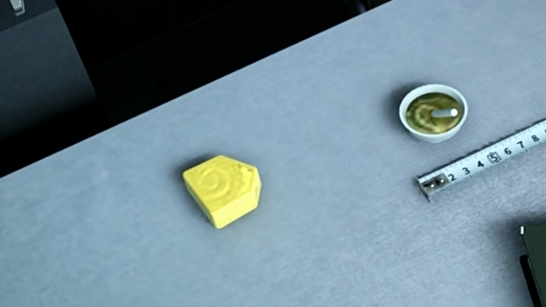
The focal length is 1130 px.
Prompt: i need the depth for the yellow block near (240, 191)
Response: Roughly 70.6 cm.

Prompt: Give me the range from the camera to the small bowl near (448, 107).
Response: Roughly 72.3 cm.

Prompt: How far back from the lens is the point at (188, 265)?
Response: Roughly 70.0 cm.

Prompt: Would the point at (150, 139) be more than 100 cm from the camera in this shot? (Y/N)
Response: N.

Prompt: Could you check if the point at (78, 241) is closer to the camera than 100 cm? (Y/N)
Response: Y.

Prompt: Depth check: is the point at (427, 250) in front of the point at (324, 48) from the camera's point of view? (Y/N)
Response: Y.

Prompt: how far apart the yellow block near (240, 191) and the small bowl near (448, 107)
Response: Roughly 14.4 cm.

Prompt: Please give distance of the point at (478, 282) from the point at (96, 169).
Response: Roughly 26.7 cm.

